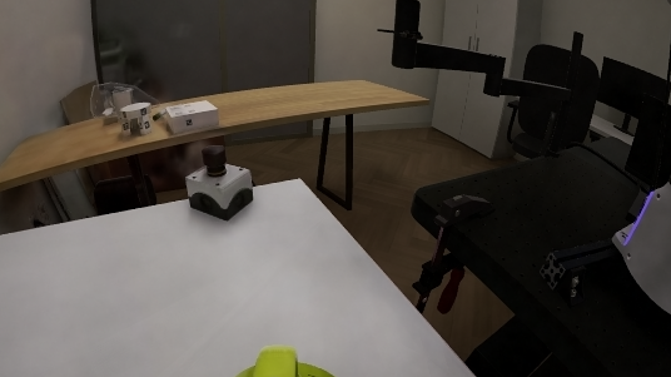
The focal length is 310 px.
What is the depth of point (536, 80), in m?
1.29
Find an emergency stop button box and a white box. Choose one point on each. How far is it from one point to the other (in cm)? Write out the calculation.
Emergency stop button box: pixel (204, 185), depth ≈ 44.4 cm
White box: pixel (188, 118), depth ≈ 94.6 cm
Difference across the image ≈ 31.0 cm
Depth difference = 94.6 - 44.4 = 50.2 cm
Straight-line distance = sqrt(difference across the image^2 + depth difference^2) = sqrt(31.0^2 + 50.2^2) = 59.0 cm
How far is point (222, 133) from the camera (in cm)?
99.4
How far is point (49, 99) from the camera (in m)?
1.23
